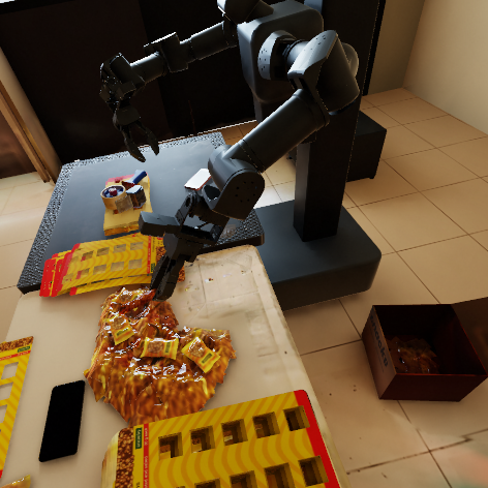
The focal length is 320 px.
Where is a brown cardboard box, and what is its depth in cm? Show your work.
Location: (470, 347)
Edge pixels: (449, 304), (456, 402)
Apparent size = √((456 − 449)² + (402 − 304)²) = 98 px
True size ≈ 38.6 cm
Distance = focal length × true size ÷ apparent size = 320 × 38.6 ÷ 98 = 126.0 cm
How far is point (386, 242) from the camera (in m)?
1.913
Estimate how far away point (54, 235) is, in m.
1.143
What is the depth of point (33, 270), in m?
1.025
